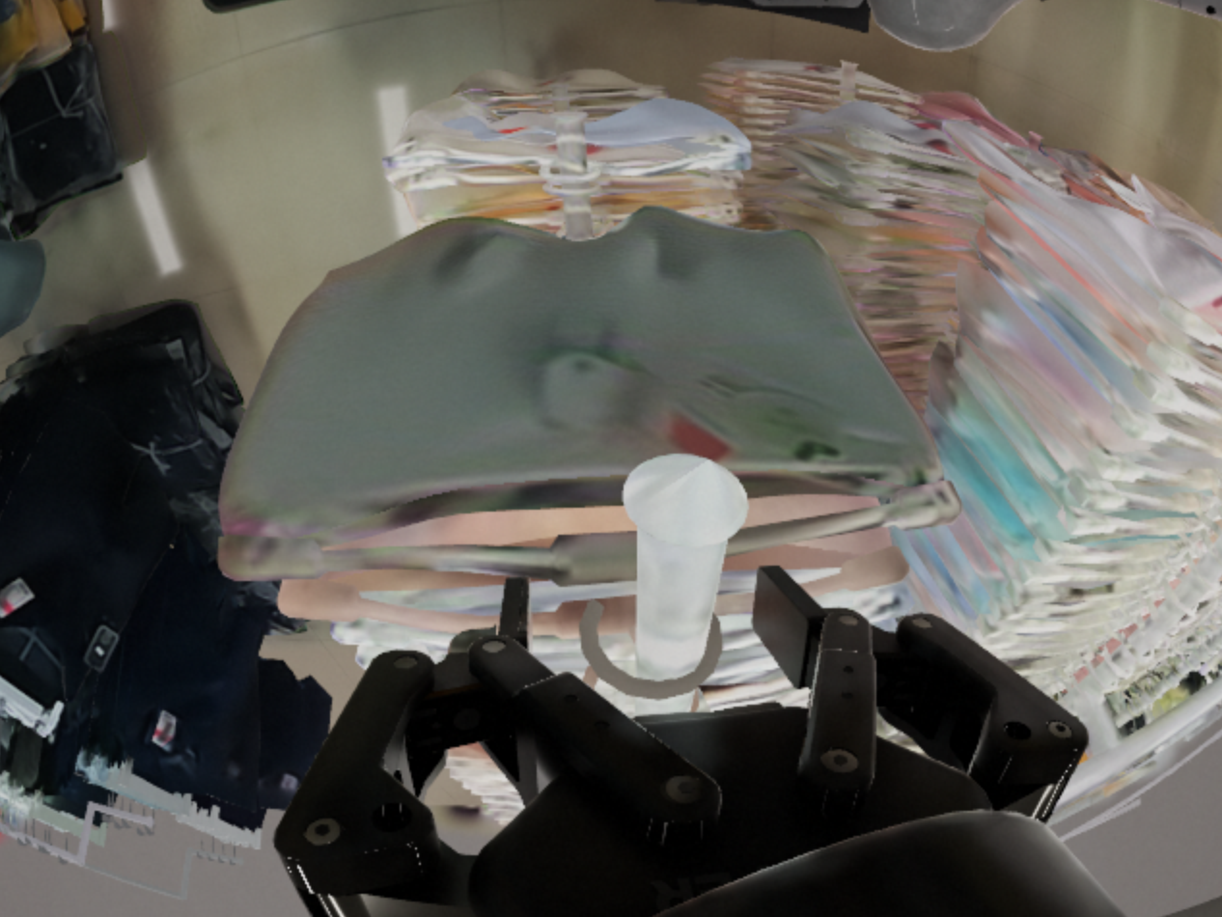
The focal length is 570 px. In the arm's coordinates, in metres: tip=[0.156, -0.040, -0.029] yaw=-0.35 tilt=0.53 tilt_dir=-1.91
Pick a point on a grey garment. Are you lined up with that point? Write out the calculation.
Grey garment: pixel (437, 414)
Going straight down, the gripper lands at: (634, 545)
Offset right in the picture ≈ -0.073 m
Offset up in the picture ≈ -0.002 m
Picture right, in the arm's axes = (cos(yaw), sin(yaw)) = (cos(-0.35), sin(-0.35)) = (0.939, -0.343)
Picture up, in the arm's axes = (-sin(yaw), cos(yaw)) = (0.343, 0.939)
Move = offset right · picture right + offset up · picture up = -0.073 · (0.939, -0.343) + (-0.002) · (0.343, 0.939) = (-0.069, 0.023) m
Goal = tip + move = (0.156, -0.040) + (-0.069, 0.023) = (0.087, -0.017) m
Distance to move = √((-0.069)² + 0.023²) = 0.073 m
Lined up (within 0.02 m)? 0.073 ≥ 0.02, so no
